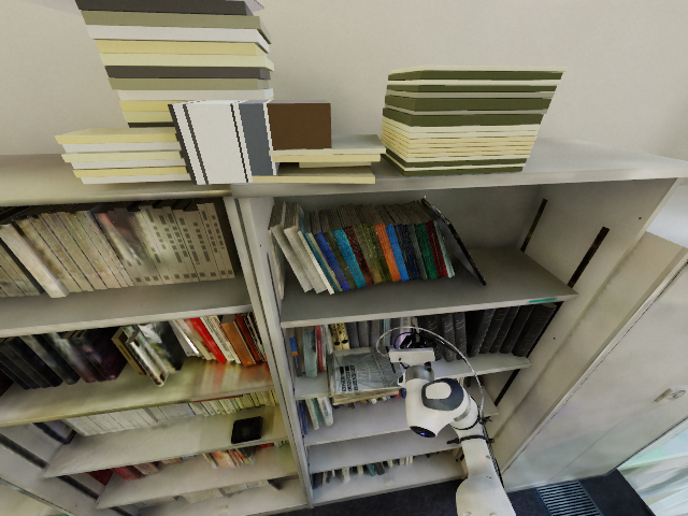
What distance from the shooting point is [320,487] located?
159.3 cm

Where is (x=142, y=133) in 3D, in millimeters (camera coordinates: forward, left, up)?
(420, 325, 200)

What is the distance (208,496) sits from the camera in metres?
1.518

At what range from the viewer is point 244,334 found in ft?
2.949

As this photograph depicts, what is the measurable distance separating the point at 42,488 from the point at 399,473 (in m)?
1.721

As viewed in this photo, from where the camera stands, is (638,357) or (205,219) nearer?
(205,219)

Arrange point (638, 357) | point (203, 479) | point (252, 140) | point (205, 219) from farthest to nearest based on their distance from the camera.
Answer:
point (203, 479) > point (638, 357) > point (205, 219) > point (252, 140)

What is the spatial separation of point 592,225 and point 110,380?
167.7 cm

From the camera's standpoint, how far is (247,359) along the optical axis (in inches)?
37.25

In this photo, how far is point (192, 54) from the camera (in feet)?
1.467

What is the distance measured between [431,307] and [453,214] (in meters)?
0.388

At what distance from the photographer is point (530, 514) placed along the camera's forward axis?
61.22 inches

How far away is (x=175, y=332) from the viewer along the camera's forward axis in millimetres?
930

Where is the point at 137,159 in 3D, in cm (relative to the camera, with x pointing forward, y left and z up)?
(42.9, 34.2, 16.2)

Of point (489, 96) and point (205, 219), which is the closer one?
point (489, 96)

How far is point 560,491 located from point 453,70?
2599 mm

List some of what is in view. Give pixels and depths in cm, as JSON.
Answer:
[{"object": "white cabinet door", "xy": [649, 350], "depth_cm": 85.9}, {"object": "turquoise issue", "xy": [335, 230], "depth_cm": 72.6}, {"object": "black leaning book", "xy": [448, 226], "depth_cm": 70.8}]

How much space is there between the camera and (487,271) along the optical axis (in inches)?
36.92
